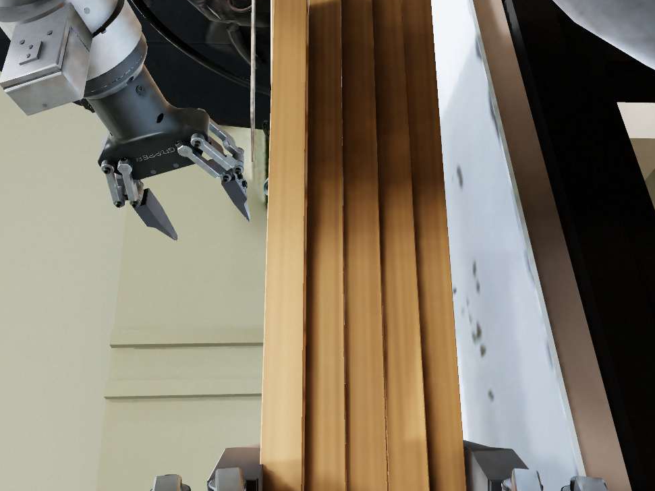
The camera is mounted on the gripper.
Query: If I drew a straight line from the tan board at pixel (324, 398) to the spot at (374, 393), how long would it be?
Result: ~0.015 m
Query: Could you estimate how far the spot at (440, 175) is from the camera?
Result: Estimated at 0.227 m.
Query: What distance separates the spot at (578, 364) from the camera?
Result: 0.236 m, roughly.
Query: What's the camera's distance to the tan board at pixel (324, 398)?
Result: 0.189 m.
